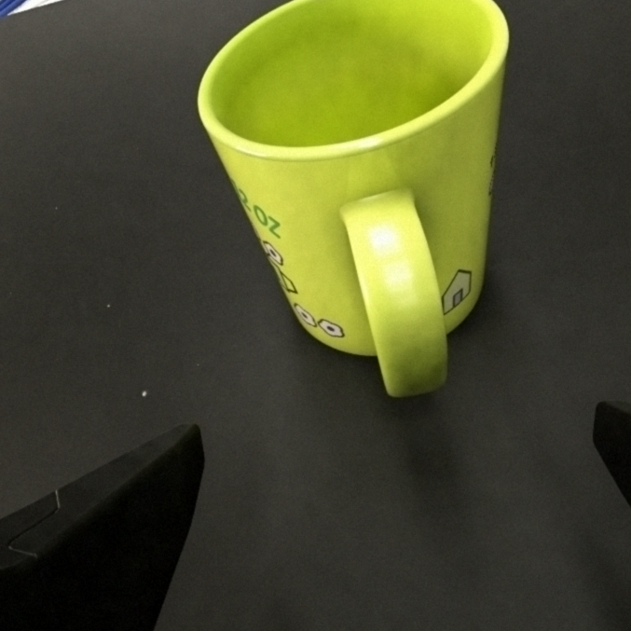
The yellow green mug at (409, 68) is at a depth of 17.3 cm.
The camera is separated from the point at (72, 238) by 28.0 cm.
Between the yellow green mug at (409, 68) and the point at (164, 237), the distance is 15.0 cm.
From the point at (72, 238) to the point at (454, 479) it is 24.1 cm.
